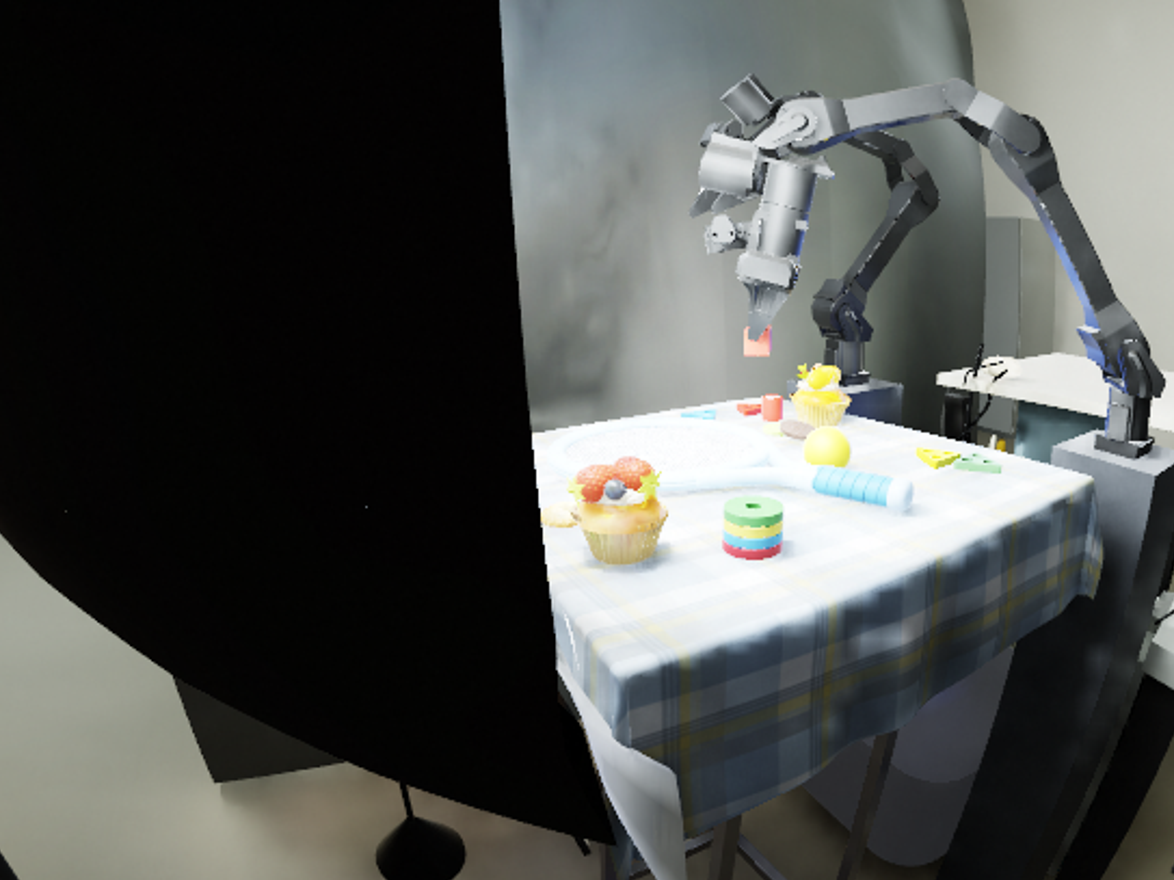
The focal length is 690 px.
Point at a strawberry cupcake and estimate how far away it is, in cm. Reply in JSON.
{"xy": [621, 500], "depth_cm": 45.2}
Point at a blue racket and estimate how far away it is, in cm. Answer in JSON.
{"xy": [569, 450], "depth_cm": 72.3}
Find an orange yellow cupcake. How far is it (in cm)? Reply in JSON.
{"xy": [826, 409], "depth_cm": 76.5}
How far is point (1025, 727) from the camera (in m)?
0.700
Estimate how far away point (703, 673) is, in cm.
36.2
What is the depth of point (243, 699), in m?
0.299
